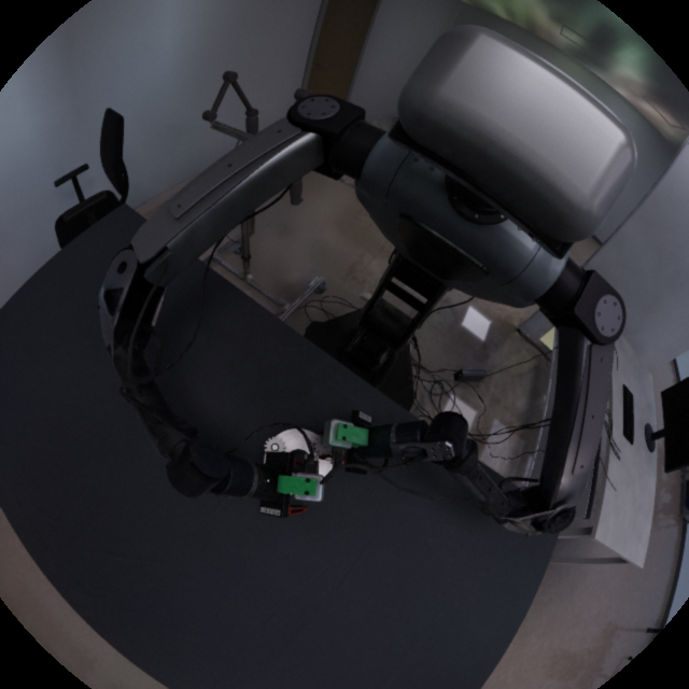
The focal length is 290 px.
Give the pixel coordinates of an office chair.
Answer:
[114, 124]

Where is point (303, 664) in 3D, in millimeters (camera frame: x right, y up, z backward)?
(-84, -645, -334)

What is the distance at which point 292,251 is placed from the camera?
202.4 cm

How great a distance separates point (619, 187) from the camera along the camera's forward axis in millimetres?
117

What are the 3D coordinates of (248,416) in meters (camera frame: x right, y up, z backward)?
(-0.199, -0.148, -0.574)

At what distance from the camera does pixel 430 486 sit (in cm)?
59.0

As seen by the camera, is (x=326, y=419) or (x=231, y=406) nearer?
(x=231, y=406)

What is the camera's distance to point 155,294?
367mm

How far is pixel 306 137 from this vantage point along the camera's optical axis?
0.333 meters

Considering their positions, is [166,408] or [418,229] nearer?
[166,408]

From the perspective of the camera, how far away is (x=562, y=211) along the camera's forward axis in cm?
14.2

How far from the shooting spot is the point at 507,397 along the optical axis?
1.879 m

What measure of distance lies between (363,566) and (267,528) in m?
0.209

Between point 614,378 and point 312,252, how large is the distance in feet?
7.148

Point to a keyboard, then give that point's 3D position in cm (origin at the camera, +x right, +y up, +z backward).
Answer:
[628, 423], at (156.8, -43.7, -104.6)

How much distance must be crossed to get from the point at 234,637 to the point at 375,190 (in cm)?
81.8

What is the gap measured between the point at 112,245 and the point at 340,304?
4.609 ft

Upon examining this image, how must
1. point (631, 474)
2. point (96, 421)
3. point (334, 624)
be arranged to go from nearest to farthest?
point (334, 624), point (96, 421), point (631, 474)

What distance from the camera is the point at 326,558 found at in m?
0.472
